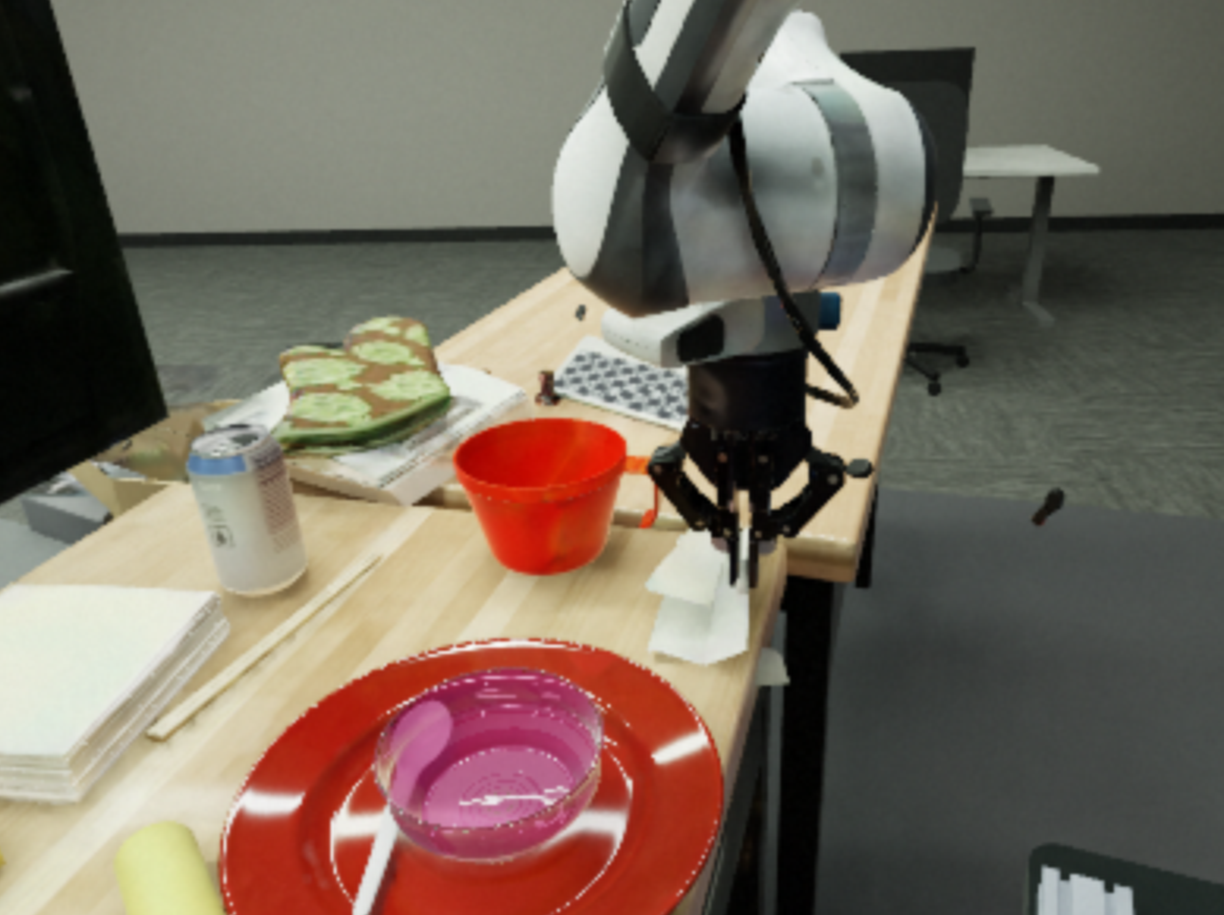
From the viewpoint of this photo, the wooden chopstick at <300, 621> is 669 mm away.
Between the pink clear bowl at <460, 800> and the drink can at <247, 558>, the one more in the foreground is the pink clear bowl.
For the pink clear bowl at <460, 800>, the width is 118 mm.
Measured end to end, the drink can at <247, 558> is approximately 132 mm.
